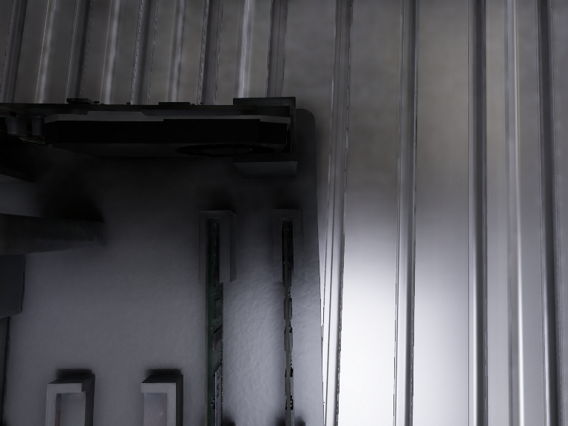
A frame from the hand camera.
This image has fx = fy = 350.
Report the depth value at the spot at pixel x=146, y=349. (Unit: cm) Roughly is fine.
Its depth is about 19 cm.

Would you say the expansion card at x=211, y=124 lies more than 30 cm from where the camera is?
No.

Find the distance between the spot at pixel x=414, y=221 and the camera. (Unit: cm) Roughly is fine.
About 20 cm from the camera.

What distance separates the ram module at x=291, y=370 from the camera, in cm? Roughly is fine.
Its depth is about 17 cm.

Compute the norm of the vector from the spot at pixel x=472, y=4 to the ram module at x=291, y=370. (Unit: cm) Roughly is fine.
Just about 25 cm.

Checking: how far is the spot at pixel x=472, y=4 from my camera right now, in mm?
The depth is 225 mm.

